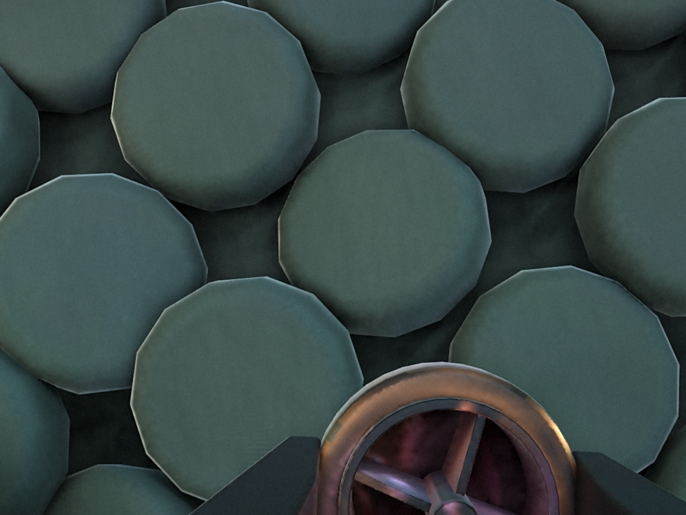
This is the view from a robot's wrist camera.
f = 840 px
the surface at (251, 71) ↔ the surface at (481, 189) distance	5.2 cm
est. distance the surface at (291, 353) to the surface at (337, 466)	5.4 cm
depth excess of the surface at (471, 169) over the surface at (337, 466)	6.9 cm
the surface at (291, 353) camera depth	15.2 cm
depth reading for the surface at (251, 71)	17.0 cm
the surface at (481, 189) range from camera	16.8 cm
